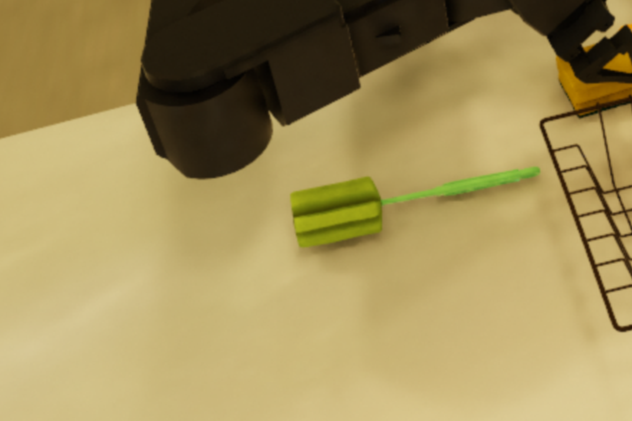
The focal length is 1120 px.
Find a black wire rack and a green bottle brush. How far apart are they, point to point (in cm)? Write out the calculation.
Black wire rack: at (631, 328), depth ≈ 86.8 cm
Green bottle brush: at (344, 204), depth ≈ 108.0 cm
Gap in the image plane ≈ 24.5 cm
Depth gap = 108.0 - 86.8 = 21.2 cm
Total distance = sqrt(gap in the image plane^2 + depth gap^2) = sqrt(24.5^2 + 21.2^2) = 32.4 cm
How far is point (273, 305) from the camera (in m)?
1.060
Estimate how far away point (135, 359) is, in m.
1.042
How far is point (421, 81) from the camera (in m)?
1.260
